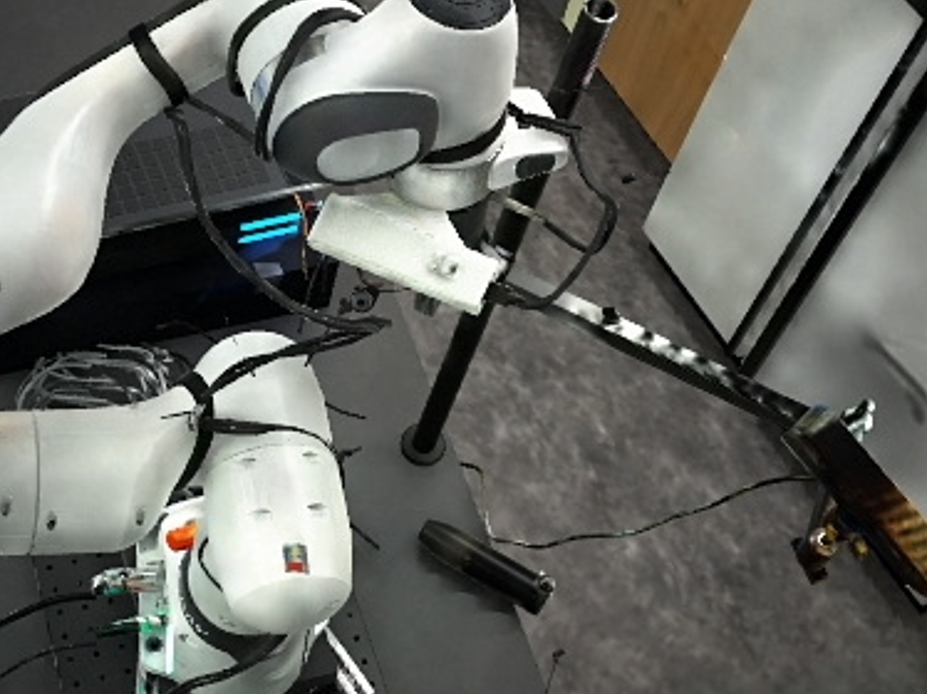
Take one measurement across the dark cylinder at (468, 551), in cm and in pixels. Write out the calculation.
Real size ≈ 14.9 cm
Edges: (424, 525), (547, 598)
Apparent size = √((547 - 424)² + (598 - 525)²) = 143 px
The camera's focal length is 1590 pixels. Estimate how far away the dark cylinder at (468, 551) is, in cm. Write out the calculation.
Distance = focal length · real size / apparent size = 1590 · 14.9 / 143 = 165.7 cm
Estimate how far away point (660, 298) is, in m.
3.06
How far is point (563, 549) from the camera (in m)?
2.70
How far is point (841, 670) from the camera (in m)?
2.64
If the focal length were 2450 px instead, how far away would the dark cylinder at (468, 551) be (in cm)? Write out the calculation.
Distance = focal length · real size / apparent size = 2450 · 14.9 / 143 = 255.3 cm
